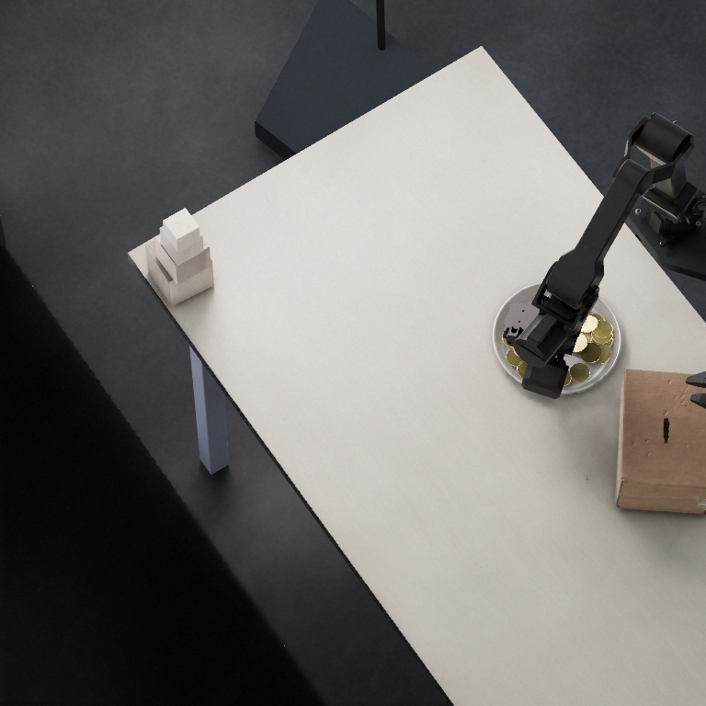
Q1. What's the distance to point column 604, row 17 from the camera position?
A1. 567 centimetres

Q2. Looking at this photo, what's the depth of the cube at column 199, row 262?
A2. 440 centimetres

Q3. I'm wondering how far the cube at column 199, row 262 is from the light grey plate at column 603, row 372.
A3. 65 centimetres

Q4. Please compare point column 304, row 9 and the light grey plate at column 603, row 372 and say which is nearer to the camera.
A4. the light grey plate at column 603, row 372

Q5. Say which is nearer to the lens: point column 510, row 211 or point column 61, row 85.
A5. point column 510, row 211

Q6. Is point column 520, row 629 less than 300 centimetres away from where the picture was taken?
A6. no

